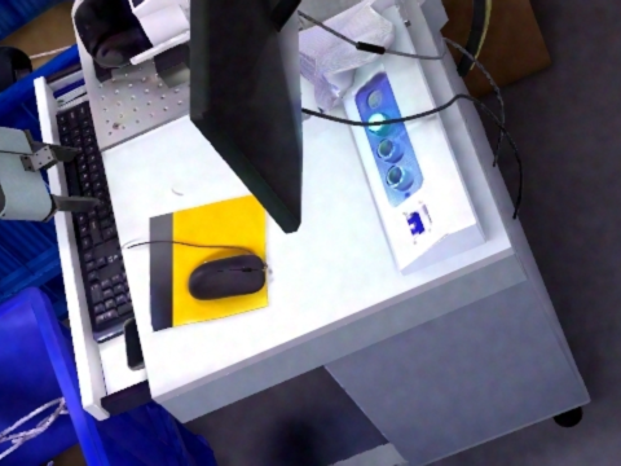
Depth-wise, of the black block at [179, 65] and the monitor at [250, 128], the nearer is the monitor.
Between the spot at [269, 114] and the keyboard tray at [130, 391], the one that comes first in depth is the spot at [269, 114].
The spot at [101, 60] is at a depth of 2.29 m.
